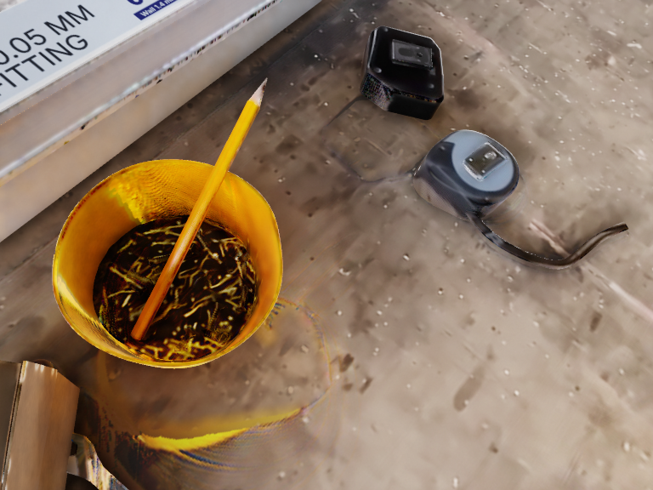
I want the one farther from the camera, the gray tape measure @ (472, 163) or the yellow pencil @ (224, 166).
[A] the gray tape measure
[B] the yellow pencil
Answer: A
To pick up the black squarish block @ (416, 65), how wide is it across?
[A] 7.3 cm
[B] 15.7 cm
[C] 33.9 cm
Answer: A
